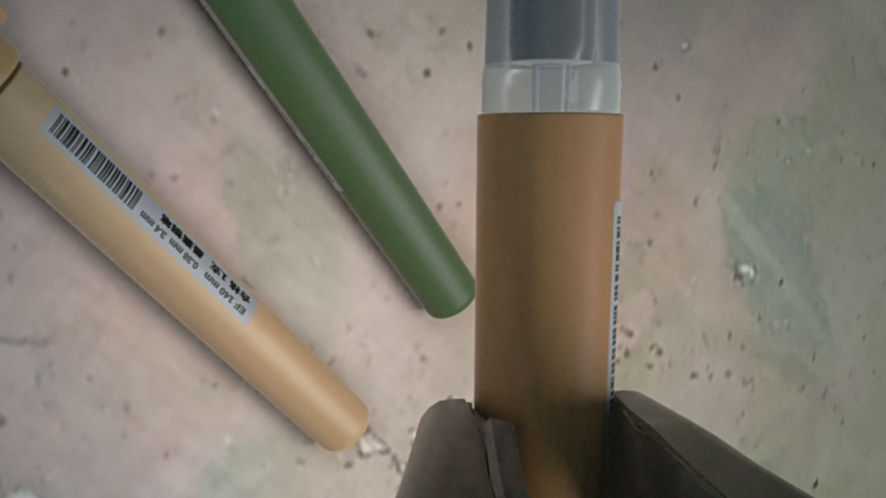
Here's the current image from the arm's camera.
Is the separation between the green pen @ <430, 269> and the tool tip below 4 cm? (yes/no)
No.
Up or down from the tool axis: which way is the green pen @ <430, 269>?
Down.
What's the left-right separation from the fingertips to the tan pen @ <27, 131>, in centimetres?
Left: 5.9 cm.
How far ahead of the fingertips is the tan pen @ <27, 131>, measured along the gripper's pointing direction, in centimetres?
6.6 cm.
